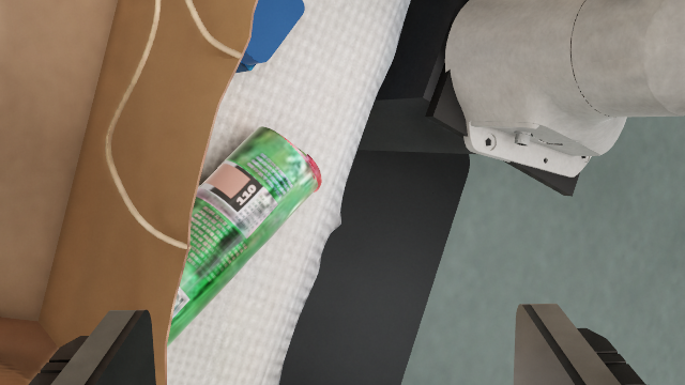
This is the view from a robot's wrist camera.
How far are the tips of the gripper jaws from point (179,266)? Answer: 7.7 inches.
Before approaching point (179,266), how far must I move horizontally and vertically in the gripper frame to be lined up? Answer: Left 2.6 inches, down 1.6 inches.
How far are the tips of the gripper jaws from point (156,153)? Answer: 10.8 inches.
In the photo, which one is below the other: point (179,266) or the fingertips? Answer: The fingertips.
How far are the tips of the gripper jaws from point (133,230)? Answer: 11.1 inches.
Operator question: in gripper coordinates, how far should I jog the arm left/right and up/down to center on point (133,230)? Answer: Left 4.2 inches, down 1.8 inches.
